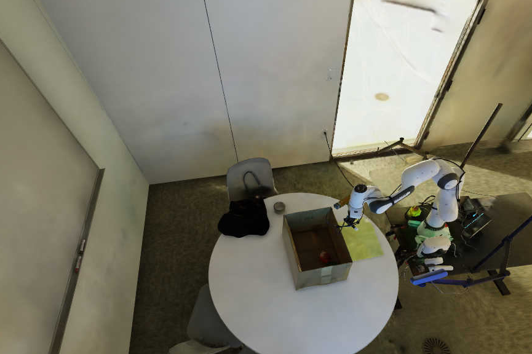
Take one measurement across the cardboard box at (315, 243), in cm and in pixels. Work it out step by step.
Real size ≈ 53.5 cm
Edge pixels: (307, 210), (326, 284)
Apparent size = √((326 - 307)² + (284 - 210)²) = 76 px
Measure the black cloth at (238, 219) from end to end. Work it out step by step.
Real size ≈ 40.6 cm
Edge pixels: (217, 224), (266, 214)
Apparent size = √((266 - 217)² + (224 - 214)²) = 50 px
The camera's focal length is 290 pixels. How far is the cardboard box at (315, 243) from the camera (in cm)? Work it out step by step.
Depth = focal length · real size / apparent size = 290 · 53.5 / 76 = 204.1 cm
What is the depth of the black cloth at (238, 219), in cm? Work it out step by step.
Depth = focal length · real size / apparent size = 290 · 40.6 / 50 = 235.5 cm
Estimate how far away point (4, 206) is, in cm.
151.6
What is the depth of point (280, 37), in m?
2.52
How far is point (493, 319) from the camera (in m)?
2.47
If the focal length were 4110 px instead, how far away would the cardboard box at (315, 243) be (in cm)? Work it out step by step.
Depth = focal length · real size / apparent size = 4110 · 53.5 / 76 = 2893.2 cm
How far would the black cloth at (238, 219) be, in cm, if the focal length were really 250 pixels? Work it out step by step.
Depth = focal length · real size / apparent size = 250 · 40.6 / 50 = 203.0 cm
